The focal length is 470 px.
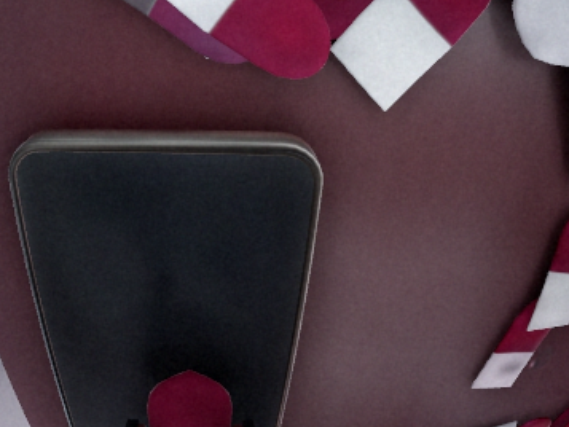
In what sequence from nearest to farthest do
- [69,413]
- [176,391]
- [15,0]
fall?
[15,0] → [176,391] → [69,413]

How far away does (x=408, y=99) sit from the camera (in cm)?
12.0

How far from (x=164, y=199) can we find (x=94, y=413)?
0.093 metres

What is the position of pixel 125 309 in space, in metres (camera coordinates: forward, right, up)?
(0.127, -0.044, -0.028)

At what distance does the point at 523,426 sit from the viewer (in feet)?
0.672

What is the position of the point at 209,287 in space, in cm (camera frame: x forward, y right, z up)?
(12.6, -2.0, -2.0)

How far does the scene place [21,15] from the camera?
96 millimetres

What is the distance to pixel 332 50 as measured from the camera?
0.108m

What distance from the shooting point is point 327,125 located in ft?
0.396

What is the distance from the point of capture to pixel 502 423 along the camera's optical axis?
0.675 ft

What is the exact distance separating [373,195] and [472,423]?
14.2 cm

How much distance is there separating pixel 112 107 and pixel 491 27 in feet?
0.338

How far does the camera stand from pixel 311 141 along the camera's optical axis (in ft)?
0.401

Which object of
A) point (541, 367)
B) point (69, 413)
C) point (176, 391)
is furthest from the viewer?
point (541, 367)

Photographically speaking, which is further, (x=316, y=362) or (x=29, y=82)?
(x=316, y=362)

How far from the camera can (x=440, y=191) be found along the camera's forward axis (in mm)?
135

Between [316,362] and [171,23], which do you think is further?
[316,362]

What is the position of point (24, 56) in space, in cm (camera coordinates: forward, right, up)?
(10.1, -6.5, 3.9)

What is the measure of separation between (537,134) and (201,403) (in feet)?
0.412

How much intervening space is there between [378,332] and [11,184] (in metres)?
0.125

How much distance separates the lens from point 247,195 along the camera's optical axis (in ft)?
0.372

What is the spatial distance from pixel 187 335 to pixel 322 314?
4.5cm

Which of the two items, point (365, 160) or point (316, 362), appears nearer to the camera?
point (365, 160)
